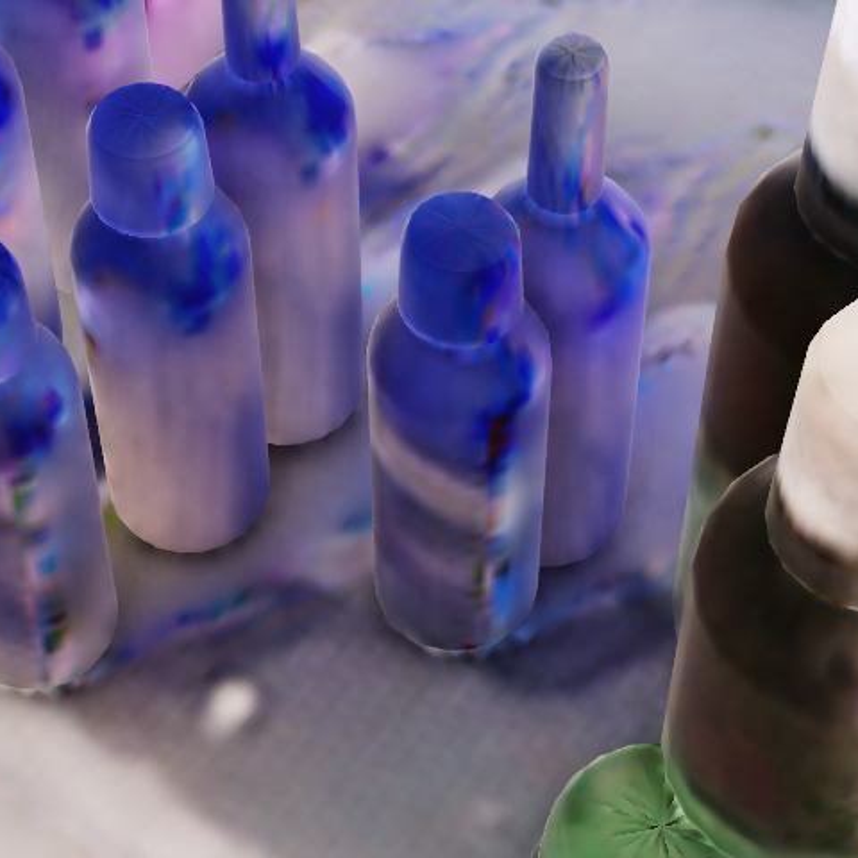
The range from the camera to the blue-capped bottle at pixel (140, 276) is 13.0 inches.
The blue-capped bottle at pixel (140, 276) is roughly 0.9 inches across.
